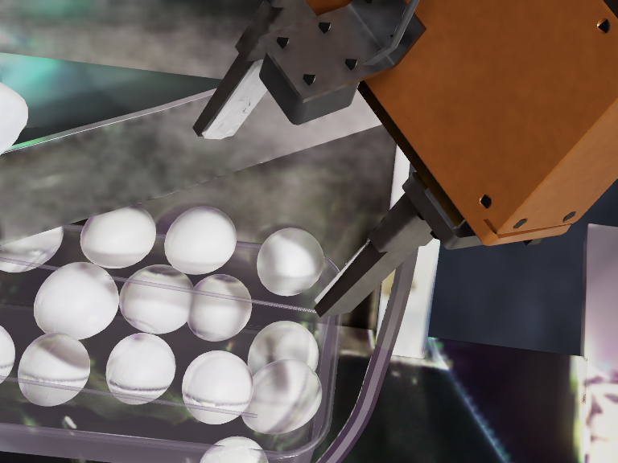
Estimate the distance between the camera and the egg at pixel (130,370). Roughly 1121 mm from the viewpoint.
Let me know the depth of the spot at pixel (415,277). Looks like 1183 mm.
Estimate the distance between the camera and the spot at pixel (614,398). That's 1214 mm.
the depth at the spot at pixel (588,258)? Depth: 1307 mm.
From where the camera sits, does the spot at pixel (142,172) lie nearer than the spot at pixel (484,419)? yes
